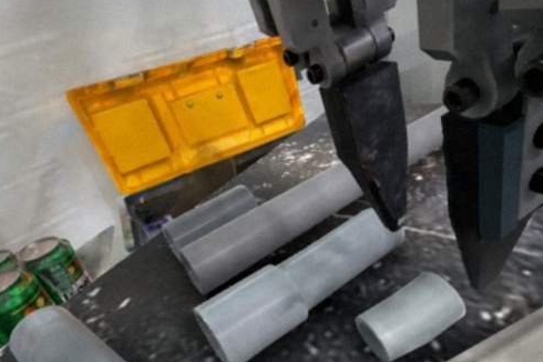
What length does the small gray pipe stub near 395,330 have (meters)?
roughly 0.040 metres
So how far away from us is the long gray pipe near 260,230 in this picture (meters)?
roughly 0.178 metres
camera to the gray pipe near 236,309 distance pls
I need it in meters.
roughly 0.128 metres
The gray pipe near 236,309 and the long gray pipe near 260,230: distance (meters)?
roughly 0.058 metres
